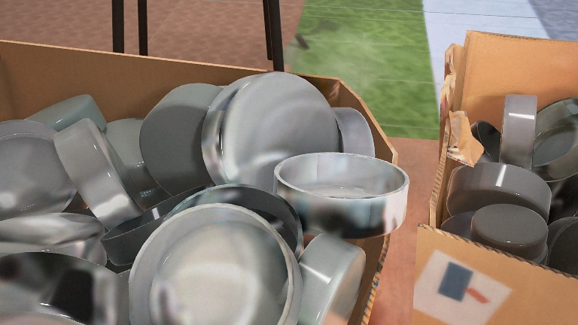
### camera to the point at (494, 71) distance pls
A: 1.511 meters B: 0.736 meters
B

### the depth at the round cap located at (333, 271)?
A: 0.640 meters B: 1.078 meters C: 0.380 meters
C

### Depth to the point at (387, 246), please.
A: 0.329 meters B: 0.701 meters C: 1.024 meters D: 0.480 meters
D

